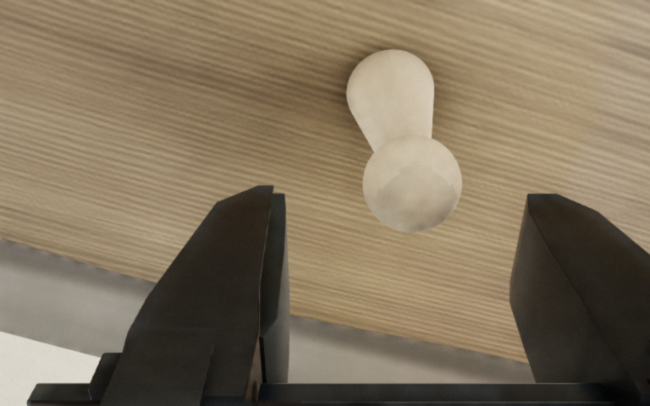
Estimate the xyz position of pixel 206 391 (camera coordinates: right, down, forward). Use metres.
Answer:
(-0.013, 0.020, 0.063)

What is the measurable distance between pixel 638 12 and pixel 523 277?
0.092 metres

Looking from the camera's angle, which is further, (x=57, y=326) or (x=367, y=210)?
(x=57, y=326)

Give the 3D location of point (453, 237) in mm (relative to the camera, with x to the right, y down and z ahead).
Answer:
(41, 11, 188)

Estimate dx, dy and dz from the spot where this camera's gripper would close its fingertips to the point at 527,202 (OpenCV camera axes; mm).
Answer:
(21, -7, -6)

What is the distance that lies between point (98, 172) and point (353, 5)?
0.091 metres

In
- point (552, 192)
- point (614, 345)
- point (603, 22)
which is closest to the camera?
point (614, 345)

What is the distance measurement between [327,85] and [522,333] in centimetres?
8.9

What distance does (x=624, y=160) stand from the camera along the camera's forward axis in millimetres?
173

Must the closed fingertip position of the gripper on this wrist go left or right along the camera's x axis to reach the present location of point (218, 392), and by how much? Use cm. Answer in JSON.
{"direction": "left", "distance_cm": 2.6}

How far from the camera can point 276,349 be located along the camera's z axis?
7.7 cm

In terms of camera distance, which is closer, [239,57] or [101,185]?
[239,57]

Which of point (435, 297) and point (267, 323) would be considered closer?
point (267, 323)

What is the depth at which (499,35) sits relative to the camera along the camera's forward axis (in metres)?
0.155

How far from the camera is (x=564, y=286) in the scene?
0.084 m

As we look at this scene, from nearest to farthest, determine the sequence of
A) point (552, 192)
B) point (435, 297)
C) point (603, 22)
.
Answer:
point (603, 22) → point (552, 192) → point (435, 297)

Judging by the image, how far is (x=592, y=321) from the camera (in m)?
0.075

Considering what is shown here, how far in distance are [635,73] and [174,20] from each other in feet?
0.411

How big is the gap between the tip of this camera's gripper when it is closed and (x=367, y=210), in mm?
75

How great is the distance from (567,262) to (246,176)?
0.362 ft

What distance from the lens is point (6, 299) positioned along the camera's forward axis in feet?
0.682

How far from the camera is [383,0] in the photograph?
15.0 cm

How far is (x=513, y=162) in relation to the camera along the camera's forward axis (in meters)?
0.174

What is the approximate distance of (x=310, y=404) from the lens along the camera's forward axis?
0.071 meters

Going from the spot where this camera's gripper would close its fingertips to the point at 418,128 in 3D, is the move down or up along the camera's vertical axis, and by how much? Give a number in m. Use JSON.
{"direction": "up", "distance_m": 0.023}

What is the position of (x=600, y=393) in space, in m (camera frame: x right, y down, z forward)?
(0.034, 0.024, 0.072)

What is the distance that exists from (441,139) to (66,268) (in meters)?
0.133
